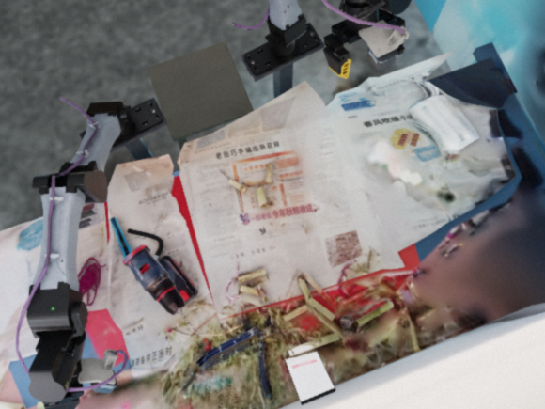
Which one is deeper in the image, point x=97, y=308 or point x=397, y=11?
Point x=97, y=308
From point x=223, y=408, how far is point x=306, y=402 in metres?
0.21 m
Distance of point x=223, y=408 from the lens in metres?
1.12 m
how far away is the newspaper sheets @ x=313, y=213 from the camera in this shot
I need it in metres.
1.24 m
